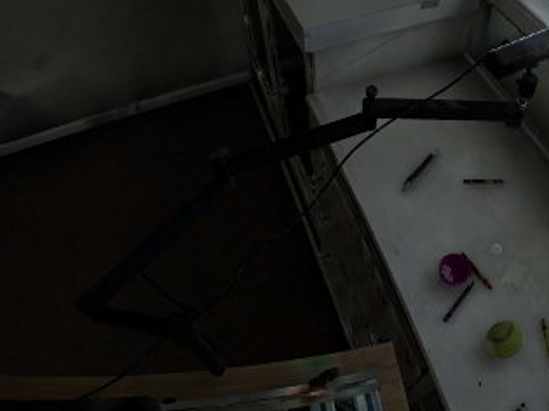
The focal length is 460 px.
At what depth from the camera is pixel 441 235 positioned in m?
0.850

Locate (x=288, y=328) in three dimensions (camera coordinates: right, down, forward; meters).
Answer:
(0.054, 0.450, 1.665)

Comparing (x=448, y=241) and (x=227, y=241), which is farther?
(x=227, y=241)

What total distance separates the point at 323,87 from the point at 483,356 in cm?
69.1

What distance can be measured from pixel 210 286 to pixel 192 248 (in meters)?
0.192

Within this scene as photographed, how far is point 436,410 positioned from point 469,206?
0.403m

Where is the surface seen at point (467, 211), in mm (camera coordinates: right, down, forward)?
(383, 21, 870)

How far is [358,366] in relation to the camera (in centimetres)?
77.6

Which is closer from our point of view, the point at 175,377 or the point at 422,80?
the point at 175,377

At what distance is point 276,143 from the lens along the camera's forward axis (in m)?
0.669

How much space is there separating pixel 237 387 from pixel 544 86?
84.4 centimetres

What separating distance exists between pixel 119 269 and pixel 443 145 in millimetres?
711

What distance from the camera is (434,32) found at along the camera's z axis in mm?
1023

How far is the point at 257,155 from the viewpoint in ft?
2.165

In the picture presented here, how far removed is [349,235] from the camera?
1.052 metres

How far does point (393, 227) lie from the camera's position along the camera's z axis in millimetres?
872

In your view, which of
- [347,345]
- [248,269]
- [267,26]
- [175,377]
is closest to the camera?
[175,377]

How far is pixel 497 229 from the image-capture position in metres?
0.840

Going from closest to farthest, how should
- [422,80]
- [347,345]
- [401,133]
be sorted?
1. [401,133]
2. [422,80]
3. [347,345]

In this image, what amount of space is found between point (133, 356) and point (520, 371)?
4.495ft

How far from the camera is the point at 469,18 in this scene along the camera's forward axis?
1014mm

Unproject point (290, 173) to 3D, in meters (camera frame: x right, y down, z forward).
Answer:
(0.069, -0.141, 2.040)
